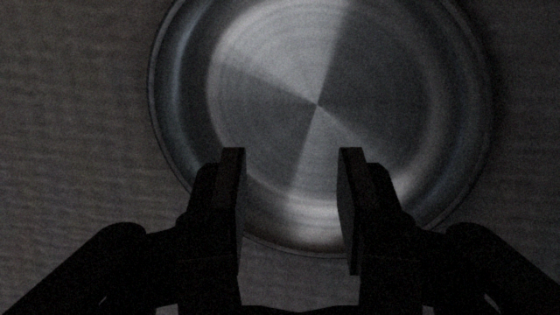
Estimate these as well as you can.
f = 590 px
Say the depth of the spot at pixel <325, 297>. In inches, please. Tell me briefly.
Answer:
About 11.8 inches from the camera.
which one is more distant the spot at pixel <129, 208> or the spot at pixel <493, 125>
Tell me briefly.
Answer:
The more distant is the spot at pixel <129, 208>.
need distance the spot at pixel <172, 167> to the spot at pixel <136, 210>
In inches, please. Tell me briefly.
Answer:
2.0 inches or so.
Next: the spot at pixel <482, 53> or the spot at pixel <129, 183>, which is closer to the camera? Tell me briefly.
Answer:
The spot at pixel <482, 53>, I think.
